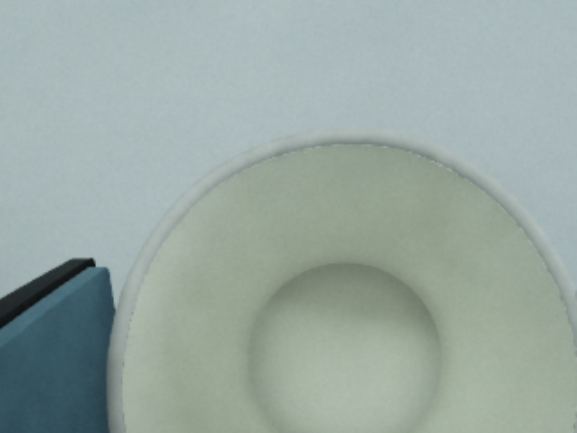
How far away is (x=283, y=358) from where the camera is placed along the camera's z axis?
0.138 meters

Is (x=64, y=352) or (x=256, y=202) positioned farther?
(x=256, y=202)

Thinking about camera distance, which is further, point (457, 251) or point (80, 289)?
point (457, 251)

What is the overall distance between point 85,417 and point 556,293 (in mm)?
69

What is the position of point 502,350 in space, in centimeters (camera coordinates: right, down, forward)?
(4.3, 2.6, 8.8)

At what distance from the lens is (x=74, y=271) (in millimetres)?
63

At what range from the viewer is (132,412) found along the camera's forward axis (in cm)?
6.7

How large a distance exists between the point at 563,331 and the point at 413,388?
3.08 inches

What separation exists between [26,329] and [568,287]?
70 millimetres

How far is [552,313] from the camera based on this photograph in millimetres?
65

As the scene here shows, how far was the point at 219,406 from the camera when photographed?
0.105m

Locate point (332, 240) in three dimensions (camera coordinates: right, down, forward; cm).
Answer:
(1.1, 0.6, 11.9)

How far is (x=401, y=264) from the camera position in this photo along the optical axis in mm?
126

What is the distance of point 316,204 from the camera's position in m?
0.093

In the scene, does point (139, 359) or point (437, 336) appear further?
point (437, 336)

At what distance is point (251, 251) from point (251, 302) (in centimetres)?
3.0

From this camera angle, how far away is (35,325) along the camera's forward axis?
4.8 centimetres
